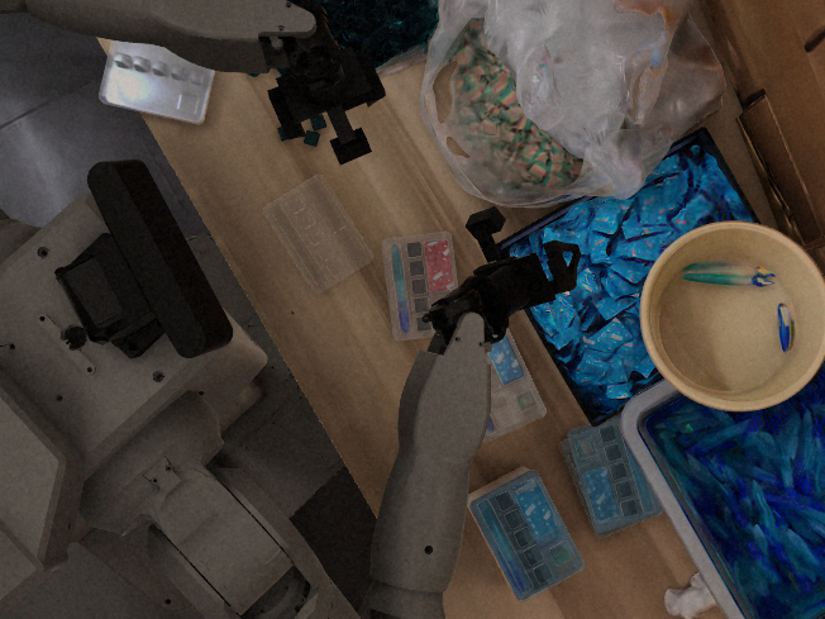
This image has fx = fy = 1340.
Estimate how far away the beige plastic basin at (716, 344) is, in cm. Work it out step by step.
Actual size ≈ 25.8 cm
Edge pixels: (736, 220), (736, 411)
Size in the image = 411 - 220 = 191 px
Depth = focal length × actual size / size in the image = 1340 × 25.8 / 191 = 181.0 cm
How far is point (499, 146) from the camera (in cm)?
200.5
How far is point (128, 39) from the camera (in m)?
1.538
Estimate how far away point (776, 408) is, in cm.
196.0
